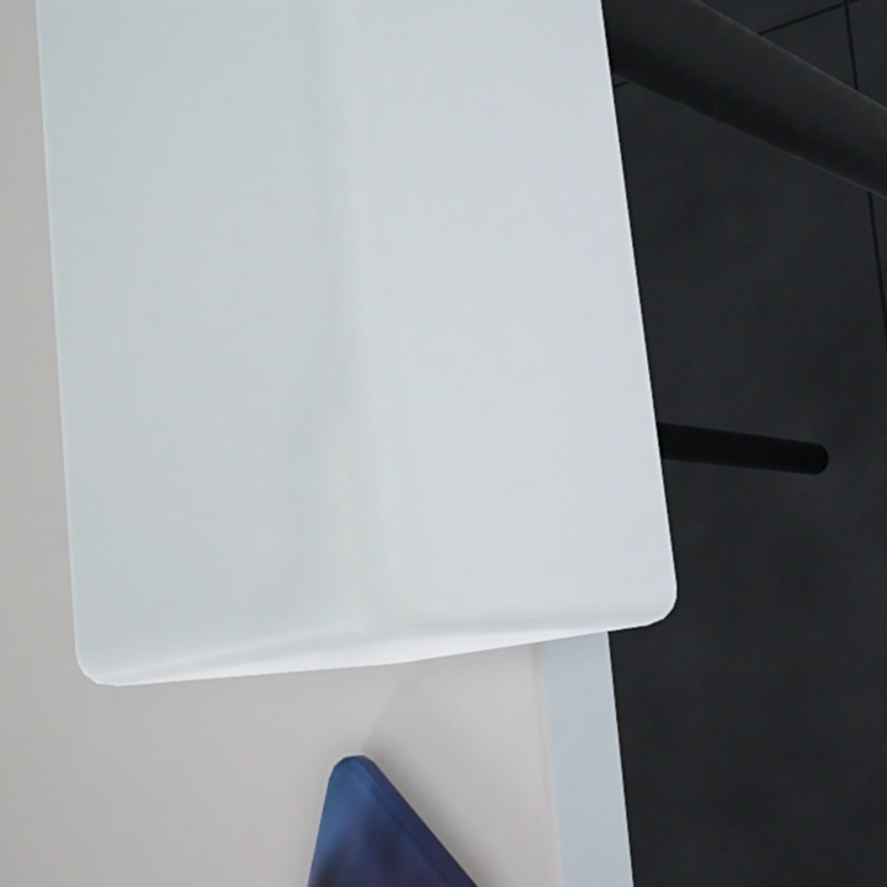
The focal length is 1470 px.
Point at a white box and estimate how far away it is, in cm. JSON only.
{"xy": [439, 315], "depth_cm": 14.6}
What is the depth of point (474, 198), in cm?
15.5
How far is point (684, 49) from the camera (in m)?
0.309
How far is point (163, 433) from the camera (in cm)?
15.1
